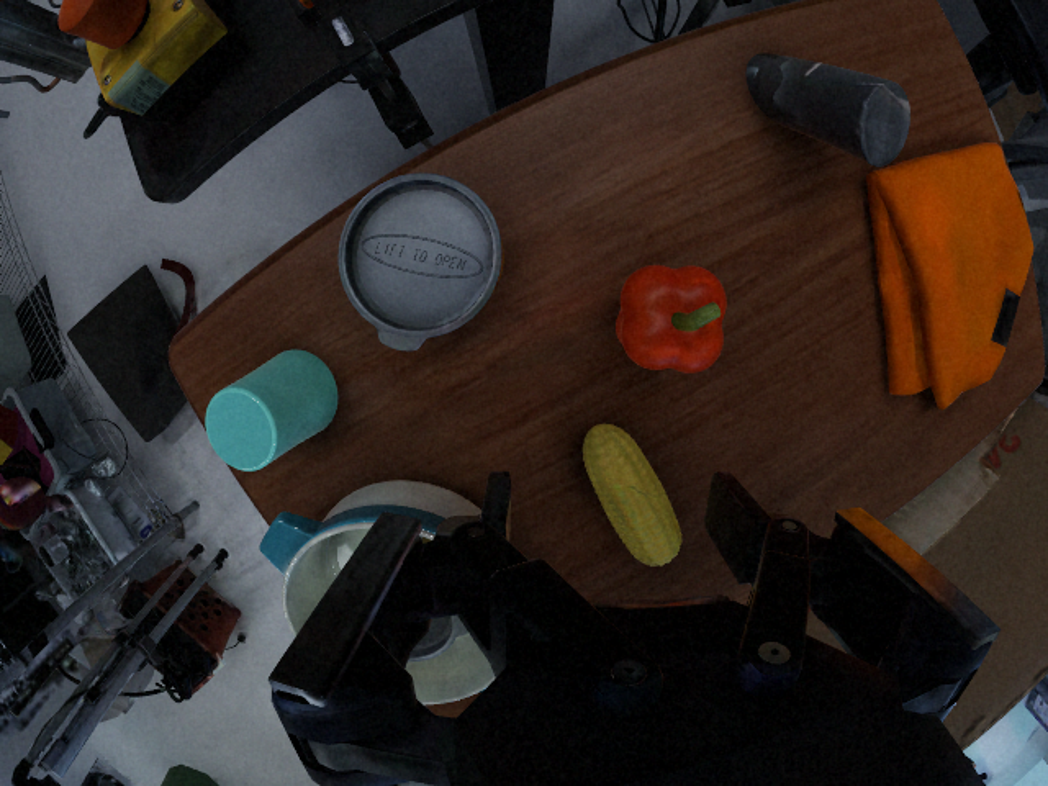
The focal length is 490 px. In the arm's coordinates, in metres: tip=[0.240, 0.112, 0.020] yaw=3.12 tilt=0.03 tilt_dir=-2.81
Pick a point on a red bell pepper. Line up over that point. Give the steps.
Red bell pepper: at (690, 318)
Where the gripper would land: (580, 414)
Gap right in the picture: about 0.030 m
Gap up in the picture: about 0.060 m
Picture right, in the arm's axes = (cos(yaw), sin(yaw)) = (cos(3.12), sin(3.12)) = (-1.000, 0.022)
Picture up, in the arm's axes = (-sin(yaw), cos(yaw)) = (-0.022, -1.000)
Move = gap right * picture right + gap up * picture up = 0.030 * (-1.000, 0.022) + 0.060 * (-0.022, -1.000) = (-0.031, -0.059) m
Goal = tip + move = (0.240, 0.112) + (-0.031, -0.059) = (0.209, 0.053) m
Distance to move = sqrt((-0.031)^2 + (-0.059)^2) = 0.067 m
Lined up already (within 0.02 m)? 0.067 >= 0.02, so no
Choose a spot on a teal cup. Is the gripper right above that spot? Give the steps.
Teal cup: at (279, 398)
Where the gripper would land: (580, 414)
Gap right in the picture: about -0.138 m
Gap up in the picture: about 0.021 m
Picture right, in the arm's axes = (cos(yaw), sin(yaw)) = (cos(3.12), sin(3.12)) = (-1.000, 0.022)
Picture up, in the arm's axes = (-sin(yaw), cos(yaw)) = (-0.022, -1.000)
Move = gap right * picture right + gap up * picture up = -0.138 * (-1.000, 0.022) + 0.021 * (-0.022, -1.000) = (0.138, -0.024) m
Goal = tip + move = (0.240, 0.112) + (0.138, -0.024) = (0.378, 0.088) m
Distance to move = sqrt(0.138^2 + (-0.024)^2) = 0.140 m
Lined up (within 0.02 m)? 0.140 >= 0.02, so no
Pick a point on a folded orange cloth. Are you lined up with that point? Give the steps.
Folded orange cloth: at (934, 251)
Where the gripper would land: (580, 414)
Gap right in the picture: about 0.215 m
Gap up in the picture: about 0.110 m
Picture right, in the arm's axes = (cos(yaw), sin(yaw)) = (cos(3.12), sin(3.12)) = (-1.000, 0.022)
Picture up, in the arm's axes = (-sin(yaw), cos(yaw)) = (-0.022, -1.000)
Move = gap right * picture right + gap up * picture up = 0.215 * (-1.000, 0.022) + 0.110 * (-0.022, -1.000) = (-0.217, -0.105) m
Goal = tip + move = (0.240, 0.112) + (-0.217, -0.105) = (0.023, 0.007) m
Distance to move = sqrt((-0.217)^2 + (-0.105)^2) = 0.241 m
Lined up (within 0.02 m)? 0.241 >= 0.02, so no
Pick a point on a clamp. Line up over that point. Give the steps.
Clamp: at (359, 64)
Where the gripper would land: (580, 414)
Gap right in the picture: about -0.110 m
Gap up in the picture: about 0.174 m
Picture right, in the arm's axes = (cos(yaw), sin(yaw)) = (cos(3.12), sin(3.12)) = (-1.000, 0.022)
Picture up, in the arm's axes = (-sin(yaw), cos(yaw)) = (-0.022, -1.000)
Move = gap right * picture right + gap up * picture up = -0.110 * (-1.000, 0.022) + 0.174 * (-0.022, -1.000) = (0.106, -0.176) m
Goal = tip + move = (0.240, 0.112) + (0.106, -0.176) = (0.346, -0.064) m
Distance to move = sqrt(0.106^2 + (-0.176)^2) = 0.205 m
Lined up already (within 0.02 m)? 0.205 >= 0.02, so no
